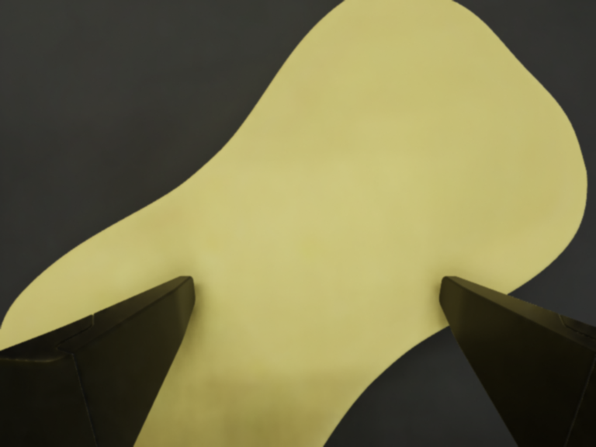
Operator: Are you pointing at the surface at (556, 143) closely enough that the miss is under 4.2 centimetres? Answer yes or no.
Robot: no
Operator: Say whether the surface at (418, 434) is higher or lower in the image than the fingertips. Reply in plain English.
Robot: In the image, the surface at (418, 434) appears lower than the fingertips.
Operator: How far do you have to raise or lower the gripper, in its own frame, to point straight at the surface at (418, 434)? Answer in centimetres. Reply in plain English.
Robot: The up/down move of the end effector in its own frame that lines it up with the surface at (418, 434) is 11.1 centimetres down.
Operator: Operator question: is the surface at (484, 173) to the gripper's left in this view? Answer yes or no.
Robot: no
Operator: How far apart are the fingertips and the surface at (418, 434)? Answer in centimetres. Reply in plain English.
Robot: The surface at (418, 434) is located 13.1 centimetres from the end effector's fingertips.
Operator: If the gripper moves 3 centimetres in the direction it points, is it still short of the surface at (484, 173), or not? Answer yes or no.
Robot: no
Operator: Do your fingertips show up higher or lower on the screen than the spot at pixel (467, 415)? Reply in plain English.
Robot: In the image, the fingertips appear higher than the spot at pixel (467, 415).
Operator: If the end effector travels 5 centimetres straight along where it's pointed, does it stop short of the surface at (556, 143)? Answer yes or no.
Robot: no
